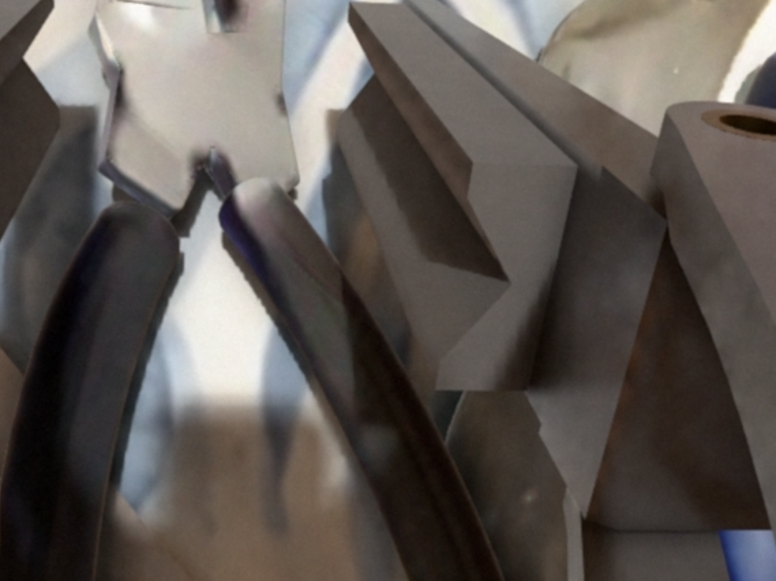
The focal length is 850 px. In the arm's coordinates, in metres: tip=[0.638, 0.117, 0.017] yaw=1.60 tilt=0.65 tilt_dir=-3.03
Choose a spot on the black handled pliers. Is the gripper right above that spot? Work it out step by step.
Black handled pliers: pixel (167, 68)
Spot straight below the gripper: (208, 106)
Error right in the image ≈ -0.007 m
Error up in the image ≈ 0.005 m
Image right, in the arm's axes = (cos(yaw), sin(yaw)) = (cos(1.60), sin(1.60)) = (-0.029, 1.000)
Image up, in the arm's axes = (-sin(yaw), cos(yaw)) = (-1.000, -0.029)
Move = error right × image right + error up × image up = -0.007 × (-0.029, 1.000) + 0.005 × (-1.000, -0.029) = (-0.005, -0.007) m
New position = tip + move = (0.638, 0.117) + (-0.005, -0.007) = (0.633, 0.110) m
Length of the move = √((-0.005)² + (-0.007)²) = 0.009 m
Lined up (within 0.02 m)? 0.009 < 0.02, so yes
